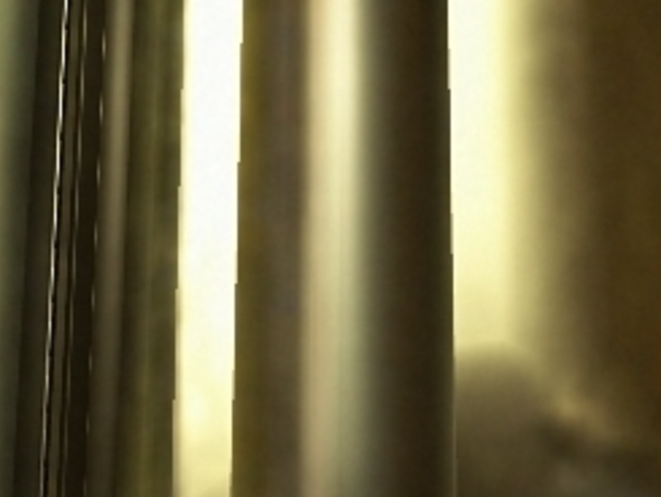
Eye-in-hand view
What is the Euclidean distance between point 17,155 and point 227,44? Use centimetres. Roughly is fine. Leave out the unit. 5
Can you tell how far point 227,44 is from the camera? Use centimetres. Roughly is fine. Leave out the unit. 24
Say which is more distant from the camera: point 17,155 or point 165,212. point 17,155
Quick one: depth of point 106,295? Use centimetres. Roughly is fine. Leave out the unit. 24
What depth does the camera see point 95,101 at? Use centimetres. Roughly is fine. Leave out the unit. 25
